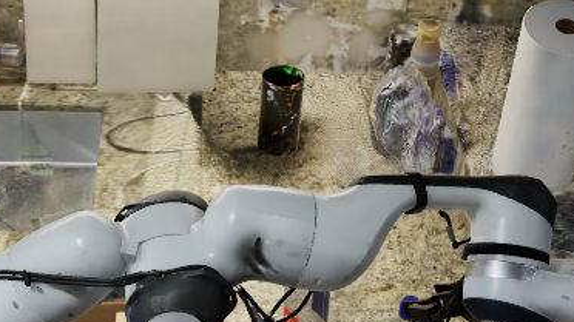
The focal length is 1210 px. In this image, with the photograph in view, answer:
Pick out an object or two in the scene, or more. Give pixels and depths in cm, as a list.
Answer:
- white paper towel roll [573, 70]: 189.3 cm
- off-white board [64, 56]: 241.3 cm
- plastic bag [414, 111]: 216.2 cm

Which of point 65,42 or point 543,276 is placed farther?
point 65,42

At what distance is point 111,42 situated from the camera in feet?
7.796

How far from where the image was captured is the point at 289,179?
223.5cm

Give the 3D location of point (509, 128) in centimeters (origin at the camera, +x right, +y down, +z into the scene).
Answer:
(37.3, -5.4, 201.8)

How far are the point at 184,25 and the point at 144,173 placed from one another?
1.089 feet

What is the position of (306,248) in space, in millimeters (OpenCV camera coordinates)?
(21, 95, 1311)

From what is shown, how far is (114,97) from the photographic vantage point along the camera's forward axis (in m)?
2.415

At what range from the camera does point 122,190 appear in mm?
2184

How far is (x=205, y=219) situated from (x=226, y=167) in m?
0.925

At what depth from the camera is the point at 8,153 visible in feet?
8.053

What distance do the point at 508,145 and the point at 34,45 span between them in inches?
38.11

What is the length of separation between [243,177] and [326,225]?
3.018 ft

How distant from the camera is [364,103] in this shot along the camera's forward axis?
244.6 centimetres

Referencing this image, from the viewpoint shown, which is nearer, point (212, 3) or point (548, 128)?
point (548, 128)

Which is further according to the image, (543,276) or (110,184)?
(110,184)

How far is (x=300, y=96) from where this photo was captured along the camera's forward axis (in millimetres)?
2223

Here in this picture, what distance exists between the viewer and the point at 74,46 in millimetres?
2406
